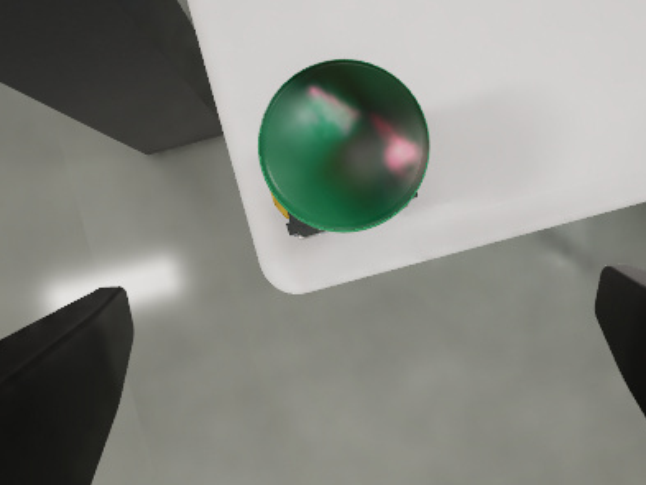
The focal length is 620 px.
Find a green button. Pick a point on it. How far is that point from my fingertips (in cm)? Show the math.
Where the fingertips would meet: pixel (366, 302), depth ≈ 11.4 cm
Green button: pixel (313, 142), depth ≈ 13.6 cm
Ahead = object depth − fingertip depth = 13.6 − 11.4 = 2.2 cm
Right of the fingertips ≈ -1.1 cm
Down from the fingertips ≈ -3.4 cm
Total distance = √(ahead² + right² + down²) = √(2.2² + (-1.1)² + (-3.4)²) = 4.2 cm
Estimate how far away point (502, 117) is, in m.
0.219
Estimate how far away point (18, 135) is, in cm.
100.5
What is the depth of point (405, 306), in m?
1.025
